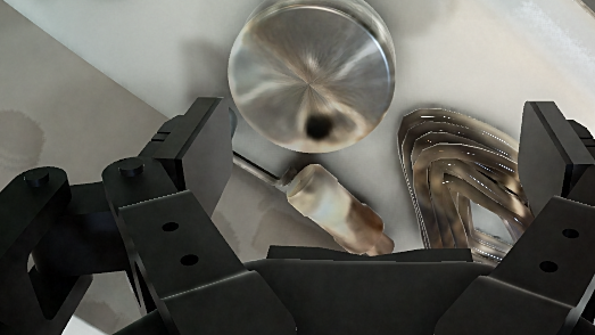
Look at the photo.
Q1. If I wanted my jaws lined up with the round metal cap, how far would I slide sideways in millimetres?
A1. Left 18 mm.

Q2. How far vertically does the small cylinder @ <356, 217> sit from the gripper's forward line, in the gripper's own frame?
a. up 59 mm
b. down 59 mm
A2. b. down 59 mm

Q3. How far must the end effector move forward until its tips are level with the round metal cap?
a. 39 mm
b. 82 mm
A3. a. 39 mm

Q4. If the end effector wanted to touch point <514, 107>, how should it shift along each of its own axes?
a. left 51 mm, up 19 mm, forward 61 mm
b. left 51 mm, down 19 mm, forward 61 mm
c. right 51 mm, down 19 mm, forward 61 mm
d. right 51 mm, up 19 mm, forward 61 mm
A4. c. right 51 mm, down 19 mm, forward 61 mm

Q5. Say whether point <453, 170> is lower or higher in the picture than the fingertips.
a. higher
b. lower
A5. b. lower

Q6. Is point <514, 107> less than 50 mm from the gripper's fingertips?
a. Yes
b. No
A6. b. No

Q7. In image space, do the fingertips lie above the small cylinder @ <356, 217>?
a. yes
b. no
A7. a. yes

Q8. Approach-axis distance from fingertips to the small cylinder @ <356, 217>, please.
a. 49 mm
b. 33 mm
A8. a. 49 mm

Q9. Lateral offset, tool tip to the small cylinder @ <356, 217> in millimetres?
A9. Left 7 mm.

